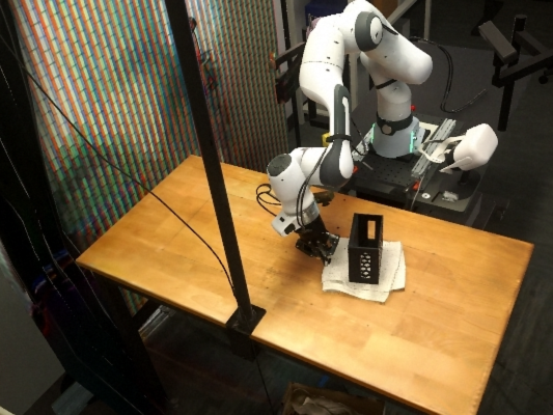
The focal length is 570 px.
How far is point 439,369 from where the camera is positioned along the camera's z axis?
1309 mm

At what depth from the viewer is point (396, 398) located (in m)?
1.278

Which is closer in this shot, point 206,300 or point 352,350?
point 352,350

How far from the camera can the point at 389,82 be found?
6.148 ft

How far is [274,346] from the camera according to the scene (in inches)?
55.88

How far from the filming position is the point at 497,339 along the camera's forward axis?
1352mm

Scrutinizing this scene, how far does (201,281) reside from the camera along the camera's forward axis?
1.607m

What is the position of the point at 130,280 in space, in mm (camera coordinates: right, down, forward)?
(-424, 212, 1643)

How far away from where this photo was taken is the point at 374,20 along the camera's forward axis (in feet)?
4.900

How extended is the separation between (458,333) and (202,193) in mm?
943

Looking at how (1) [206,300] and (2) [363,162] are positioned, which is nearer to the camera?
(1) [206,300]

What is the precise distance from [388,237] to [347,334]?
1.208ft

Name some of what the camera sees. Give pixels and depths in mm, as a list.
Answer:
- black open-top container (358,238): 1591 mm
- headset (469,144): 1740 mm

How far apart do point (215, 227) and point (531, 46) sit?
1.146 m

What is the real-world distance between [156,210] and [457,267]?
3.155ft

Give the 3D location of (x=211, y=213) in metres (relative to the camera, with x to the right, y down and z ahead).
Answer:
(-0.211, 0.018, 1.835)

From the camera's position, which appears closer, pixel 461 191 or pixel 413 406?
pixel 413 406

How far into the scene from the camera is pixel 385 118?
1.925 m
